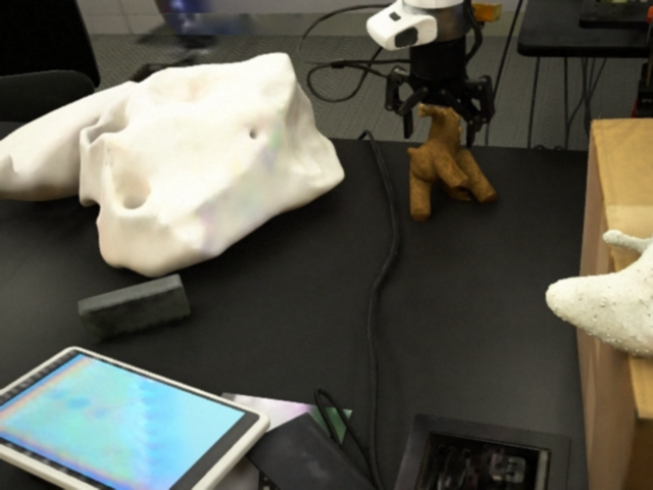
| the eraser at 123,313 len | 12.8 cm |
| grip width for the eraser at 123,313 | 5.8 cm |
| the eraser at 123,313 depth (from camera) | 95.0 cm |
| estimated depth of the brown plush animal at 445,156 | 105.5 cm |
